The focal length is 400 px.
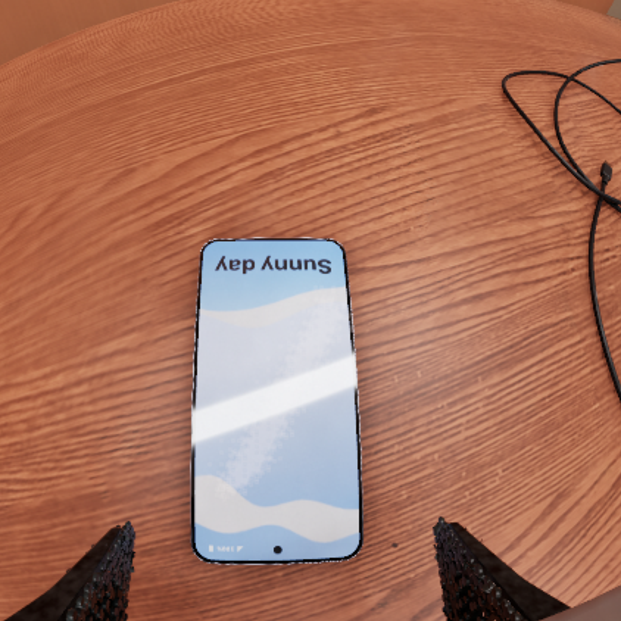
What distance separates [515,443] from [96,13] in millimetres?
517

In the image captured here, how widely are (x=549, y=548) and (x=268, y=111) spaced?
324 mm

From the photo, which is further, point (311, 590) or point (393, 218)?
point (393, 218)

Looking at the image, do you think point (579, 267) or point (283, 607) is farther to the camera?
point (579, 267)

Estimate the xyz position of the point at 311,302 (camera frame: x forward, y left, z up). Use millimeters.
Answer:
(195, 0, 4)

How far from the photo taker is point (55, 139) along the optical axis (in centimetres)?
24.0

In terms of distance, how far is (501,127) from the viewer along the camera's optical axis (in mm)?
276

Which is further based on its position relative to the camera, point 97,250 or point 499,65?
point 499,65

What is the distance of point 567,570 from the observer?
0.160m

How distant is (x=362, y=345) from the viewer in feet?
0.652

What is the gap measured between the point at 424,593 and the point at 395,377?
0.110m

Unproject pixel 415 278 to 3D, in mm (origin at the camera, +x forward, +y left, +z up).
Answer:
(216, -58, 17)

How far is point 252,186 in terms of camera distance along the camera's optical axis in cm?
23.1

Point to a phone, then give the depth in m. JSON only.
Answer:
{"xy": [261, 328], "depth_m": 0.187}

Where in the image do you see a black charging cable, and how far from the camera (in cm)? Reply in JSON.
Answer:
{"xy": [615, 380], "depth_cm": 19.9}

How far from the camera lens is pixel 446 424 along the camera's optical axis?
7.36 inches

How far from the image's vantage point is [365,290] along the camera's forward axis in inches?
8.27

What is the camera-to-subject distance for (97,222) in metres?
0.214
